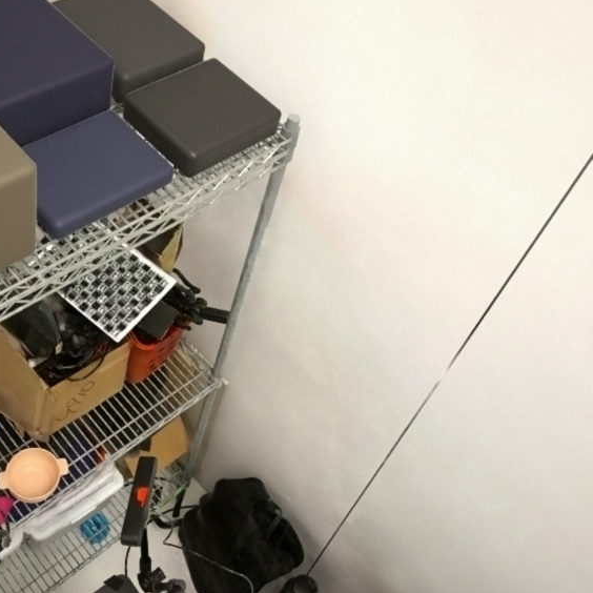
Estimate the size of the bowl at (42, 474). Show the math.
Actual size ≈ 12.3 cm
Edge pixels: (15, 497), (48, 452)
Size in the image = √((48 − 15)² + (497 − 452)²) = 56 px
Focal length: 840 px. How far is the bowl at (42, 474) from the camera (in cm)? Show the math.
Depth = focal length × actual size ÷ size in the image = 840 × 12.3 ÷ 56 = 184.5 cm
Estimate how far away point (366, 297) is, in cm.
171.5
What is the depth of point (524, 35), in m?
1.212
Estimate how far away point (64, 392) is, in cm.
187.2
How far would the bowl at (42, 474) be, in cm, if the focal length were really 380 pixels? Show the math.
Depth = focal length × actual size ÷ size in the image = 380 × 12.3 ÷ 56 = 83.5 cm
